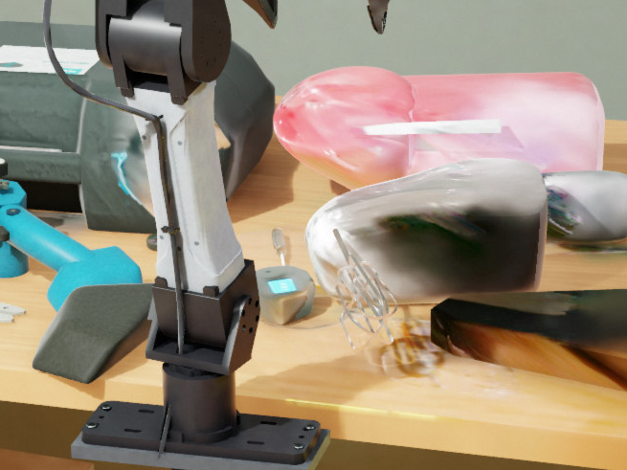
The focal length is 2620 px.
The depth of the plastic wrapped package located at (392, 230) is 2.48 m.
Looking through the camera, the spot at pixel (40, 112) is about 2.75 m away.
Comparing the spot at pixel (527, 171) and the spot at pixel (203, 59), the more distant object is the spot at pixel (527, 171).
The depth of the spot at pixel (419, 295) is 2.51 m.
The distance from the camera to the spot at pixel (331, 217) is 2.52 m.
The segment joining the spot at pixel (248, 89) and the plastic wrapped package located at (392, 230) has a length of 0.42 m.
